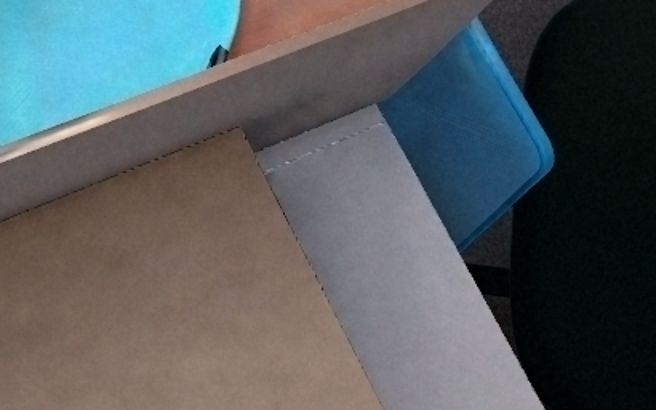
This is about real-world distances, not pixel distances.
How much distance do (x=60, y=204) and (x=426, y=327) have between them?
0.976 ft

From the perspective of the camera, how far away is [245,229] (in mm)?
634

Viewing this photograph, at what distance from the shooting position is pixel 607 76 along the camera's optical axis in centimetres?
105.4

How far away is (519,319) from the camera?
3.197ft

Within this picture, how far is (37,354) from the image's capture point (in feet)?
1.92

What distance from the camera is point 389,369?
764mm

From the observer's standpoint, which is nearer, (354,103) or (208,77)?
(208,77)

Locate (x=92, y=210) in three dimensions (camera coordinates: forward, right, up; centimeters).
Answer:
(61.9, -14.0, -0.3)

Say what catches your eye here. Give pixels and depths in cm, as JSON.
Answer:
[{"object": "long upright panel", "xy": [332, 56], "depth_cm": 57.8}]

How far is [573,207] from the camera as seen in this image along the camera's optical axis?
998mm

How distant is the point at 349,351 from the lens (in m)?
0.62

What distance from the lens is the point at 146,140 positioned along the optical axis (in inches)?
22.48

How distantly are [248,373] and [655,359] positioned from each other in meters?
0.50

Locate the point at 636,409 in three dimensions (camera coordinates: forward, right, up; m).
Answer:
(0.945, 0.276, -0.183)

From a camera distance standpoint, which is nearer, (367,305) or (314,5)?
(314,5)

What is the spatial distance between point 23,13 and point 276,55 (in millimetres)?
236

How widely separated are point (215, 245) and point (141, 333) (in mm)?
68
